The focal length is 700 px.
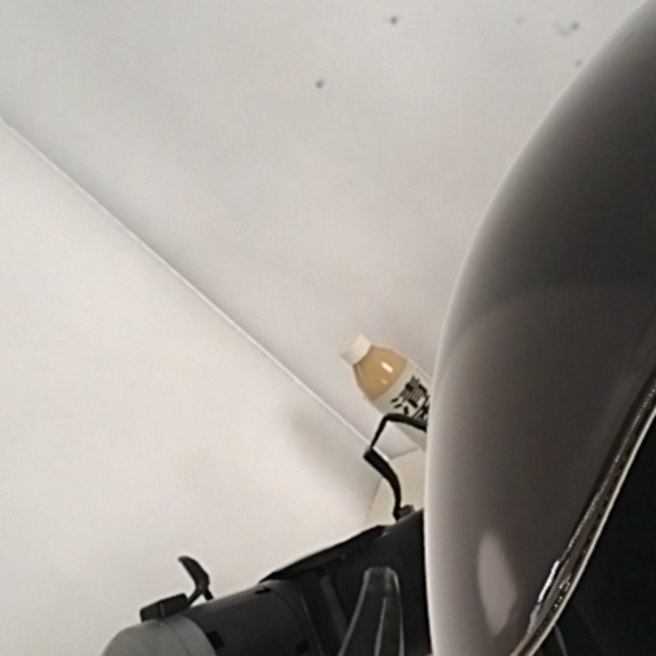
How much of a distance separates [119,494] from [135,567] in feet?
0.228

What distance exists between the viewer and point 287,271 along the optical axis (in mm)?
787

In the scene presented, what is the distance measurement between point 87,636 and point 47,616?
3.9 centimetres

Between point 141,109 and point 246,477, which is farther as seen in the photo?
point 246,477

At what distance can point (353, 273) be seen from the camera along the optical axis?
750 mm

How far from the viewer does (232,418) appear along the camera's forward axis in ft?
2.725

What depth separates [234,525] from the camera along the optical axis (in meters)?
0.782

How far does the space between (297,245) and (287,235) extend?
0.049 ft

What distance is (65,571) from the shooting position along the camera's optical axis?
2.194 ft

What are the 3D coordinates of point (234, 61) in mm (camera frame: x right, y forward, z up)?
(-81, 634, 239)

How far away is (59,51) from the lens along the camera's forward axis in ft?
2.313

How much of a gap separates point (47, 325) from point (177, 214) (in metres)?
0.173

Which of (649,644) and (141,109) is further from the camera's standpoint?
(141,109)

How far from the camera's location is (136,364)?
785mm

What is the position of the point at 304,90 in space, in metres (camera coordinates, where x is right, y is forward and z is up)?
(-0.020, 0.626, 0.212)

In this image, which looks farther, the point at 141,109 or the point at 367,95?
the point at 141,109

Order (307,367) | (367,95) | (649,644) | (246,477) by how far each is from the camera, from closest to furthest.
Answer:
(649,644) → (367,95) → (246,477) → (307,367)

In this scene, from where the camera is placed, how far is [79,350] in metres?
0.753

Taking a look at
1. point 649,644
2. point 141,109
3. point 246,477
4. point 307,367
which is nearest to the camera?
point 649,644

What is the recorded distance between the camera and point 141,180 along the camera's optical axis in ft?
2.555

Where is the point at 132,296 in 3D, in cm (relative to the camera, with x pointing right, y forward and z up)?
(-21.2, 81.2, 3.7)

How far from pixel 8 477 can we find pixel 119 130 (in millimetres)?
347

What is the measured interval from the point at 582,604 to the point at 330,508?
0.754m
